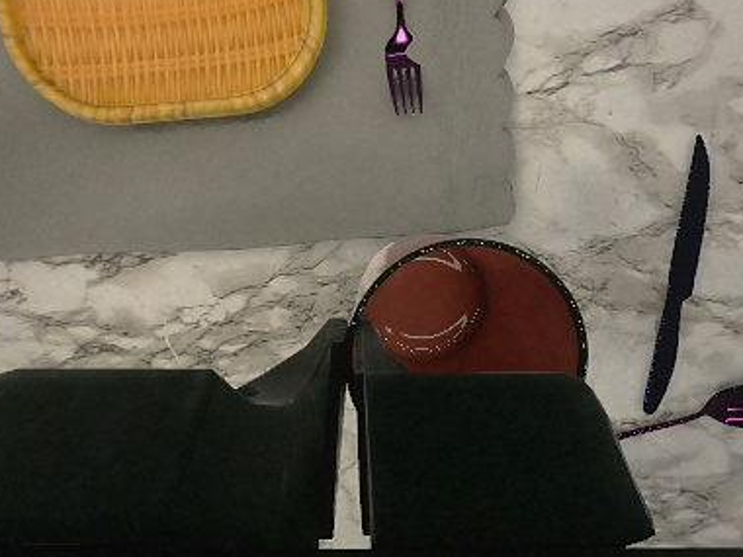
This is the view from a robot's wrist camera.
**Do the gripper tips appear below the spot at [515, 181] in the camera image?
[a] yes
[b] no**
[a]

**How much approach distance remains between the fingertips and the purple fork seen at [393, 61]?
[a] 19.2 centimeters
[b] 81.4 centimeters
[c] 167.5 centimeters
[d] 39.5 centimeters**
[a]

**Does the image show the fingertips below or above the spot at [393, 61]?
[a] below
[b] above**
[a]

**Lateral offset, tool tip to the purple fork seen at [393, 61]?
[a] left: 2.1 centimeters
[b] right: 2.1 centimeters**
[b]

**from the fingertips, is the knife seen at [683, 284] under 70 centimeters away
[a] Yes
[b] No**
[a]

